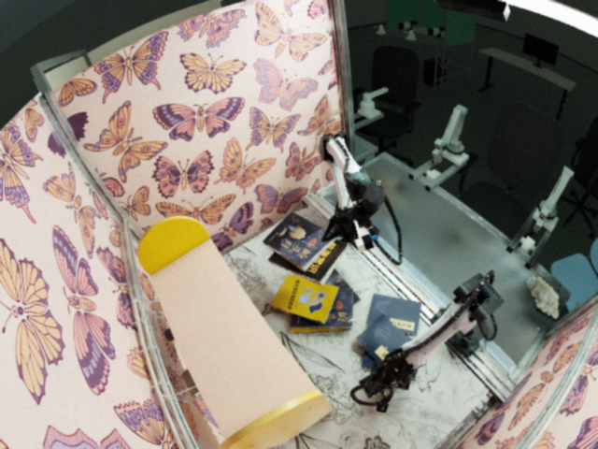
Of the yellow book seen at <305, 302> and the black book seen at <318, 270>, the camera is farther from the yellow book.
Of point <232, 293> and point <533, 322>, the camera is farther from point <533, 322>.
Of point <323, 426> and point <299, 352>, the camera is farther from point <299, 352>.
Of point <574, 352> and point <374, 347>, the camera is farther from point <374, 347>.
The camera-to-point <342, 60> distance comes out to 39.5 in.
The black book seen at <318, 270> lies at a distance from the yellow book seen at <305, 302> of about 10.0 in.
